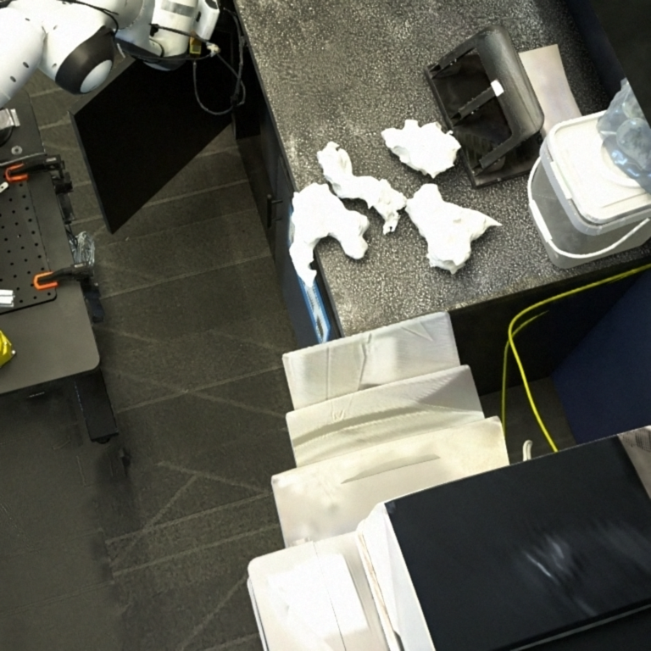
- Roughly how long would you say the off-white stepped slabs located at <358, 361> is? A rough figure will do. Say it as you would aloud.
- thirty centimetres
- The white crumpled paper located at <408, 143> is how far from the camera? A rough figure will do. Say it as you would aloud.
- one hundred eighty-six centimetres
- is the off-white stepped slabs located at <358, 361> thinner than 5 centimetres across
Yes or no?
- no
